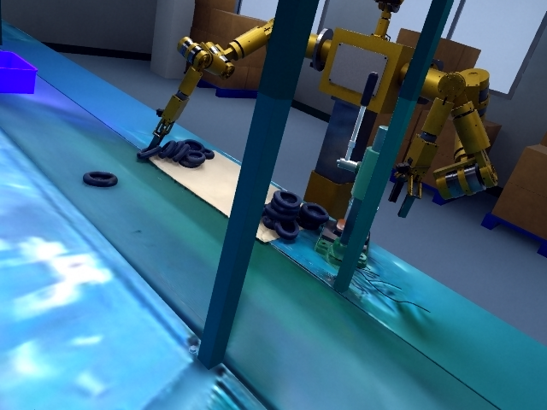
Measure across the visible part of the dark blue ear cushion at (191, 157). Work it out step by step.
True span ≈ 8.3 cm
Edges: (183, 157), (205, 157)
Span in pixels = 205 - 183 = 22 px
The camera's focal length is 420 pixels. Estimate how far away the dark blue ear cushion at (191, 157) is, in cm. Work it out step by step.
Distance from the camera = focal length × true span / span in pixels = 420 × 8.3 / 22 = 158.5 cm
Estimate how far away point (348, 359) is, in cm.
87.3
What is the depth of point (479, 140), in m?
1.115
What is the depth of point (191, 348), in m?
0.784
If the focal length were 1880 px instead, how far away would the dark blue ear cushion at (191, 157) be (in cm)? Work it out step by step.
Distance from the camera = focal length × true span / span in pixels = 1880 × 8.3 / 22 = 709.3 cm
